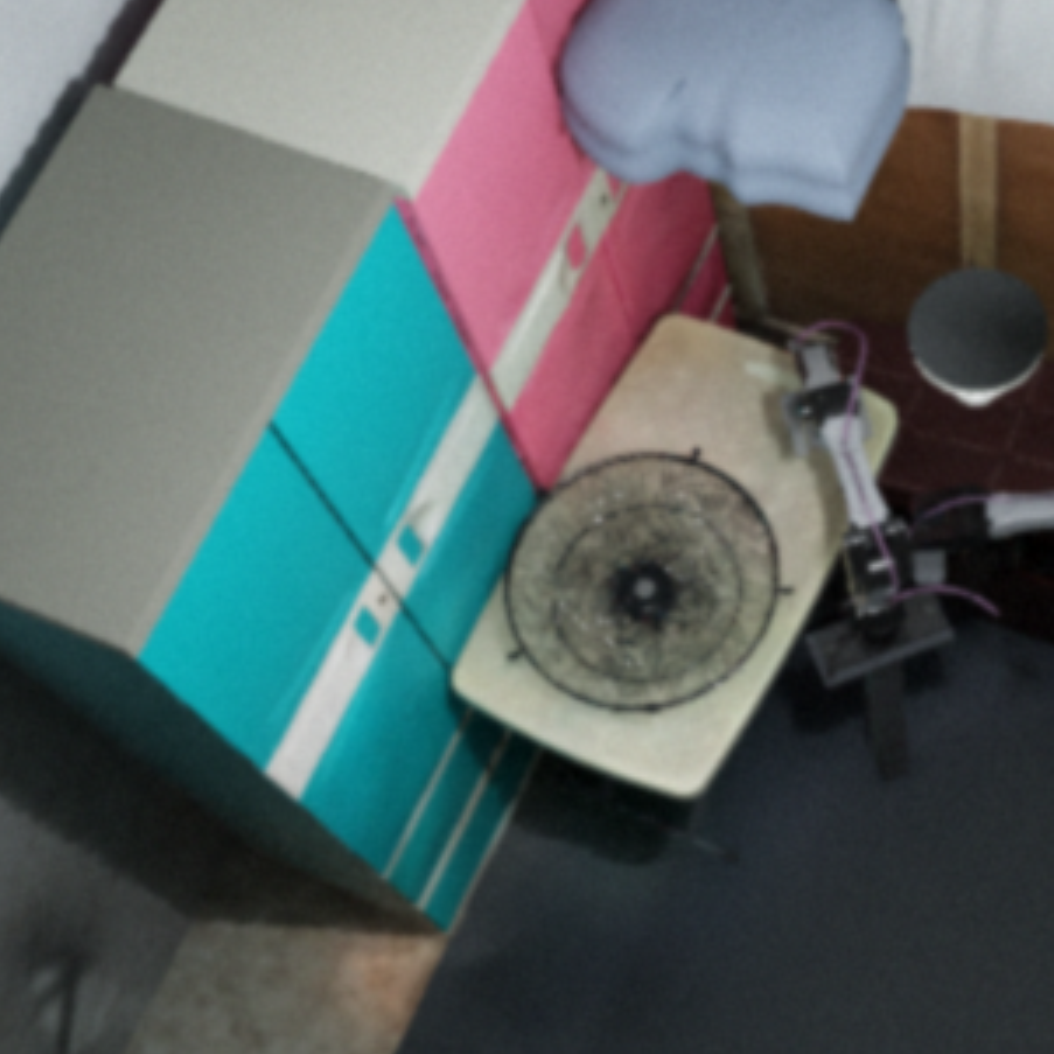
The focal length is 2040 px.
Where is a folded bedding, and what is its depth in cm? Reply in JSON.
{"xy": [782, 33], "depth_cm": 283.9}
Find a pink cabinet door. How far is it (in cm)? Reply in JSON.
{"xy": [481, 204], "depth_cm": 289.0}
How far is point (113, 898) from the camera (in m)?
3.73
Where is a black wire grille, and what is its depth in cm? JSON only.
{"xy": [660, 597], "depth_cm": 338.3}
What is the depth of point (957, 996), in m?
3.85
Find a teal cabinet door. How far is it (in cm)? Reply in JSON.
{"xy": [383, 351], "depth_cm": 281.3}
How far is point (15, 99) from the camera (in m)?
2.72
